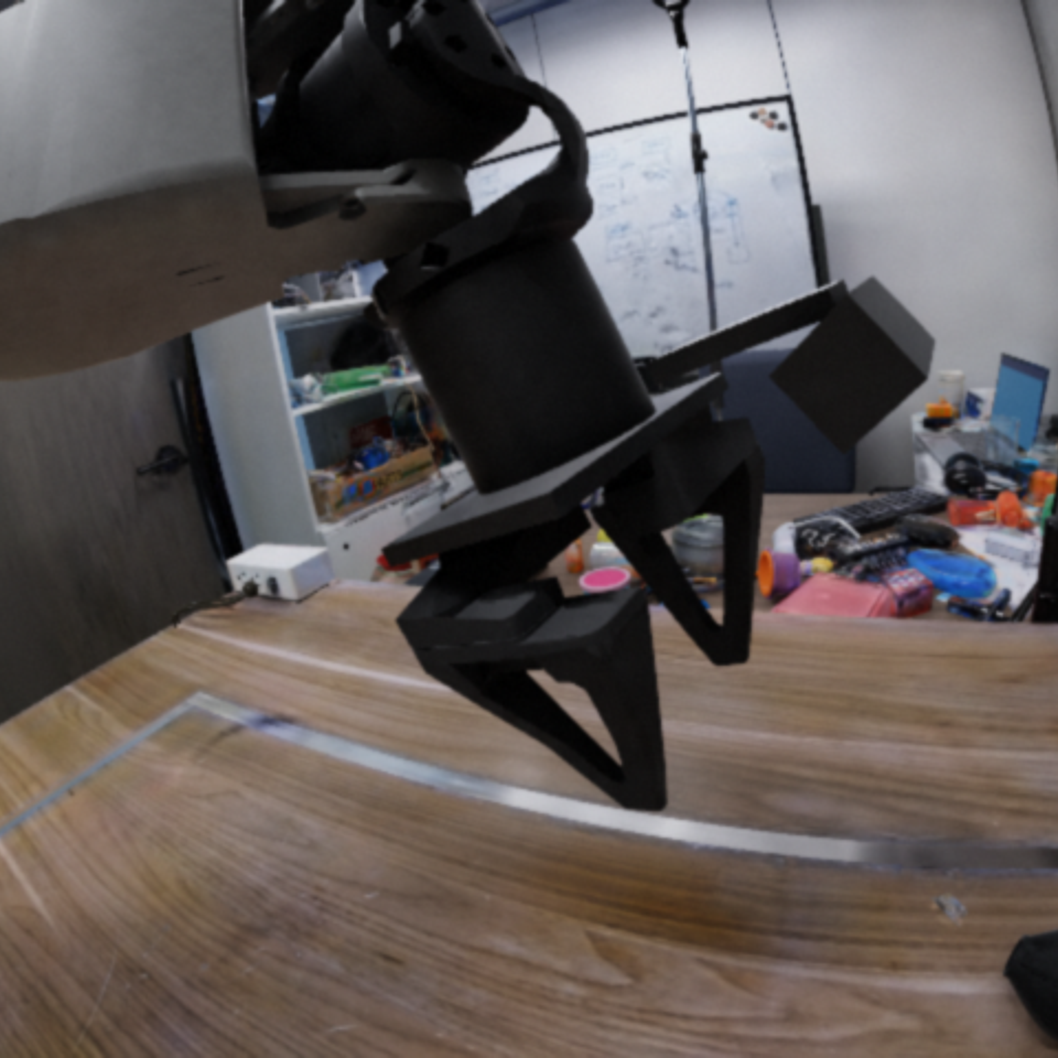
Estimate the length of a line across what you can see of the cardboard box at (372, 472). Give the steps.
Actual size: about 19.6 cm
Edges: (361, 447), (385, 502)
Apparent size = sqrt((385 - 361)^2 + (502 - 447)^2) = 60 px
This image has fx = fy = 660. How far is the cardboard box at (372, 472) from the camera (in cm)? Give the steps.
Depth = focal length * actual size / apparent size = 660 * 19.6 / 60 = 215.6 cm
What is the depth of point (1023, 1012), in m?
0.171
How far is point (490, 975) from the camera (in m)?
0.260
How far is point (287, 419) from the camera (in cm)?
177.1
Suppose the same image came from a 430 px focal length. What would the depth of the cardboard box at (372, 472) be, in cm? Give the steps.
Depth = focal length * actual size / apparent size = 430 * 19.6 / 60 = 140.5 cm
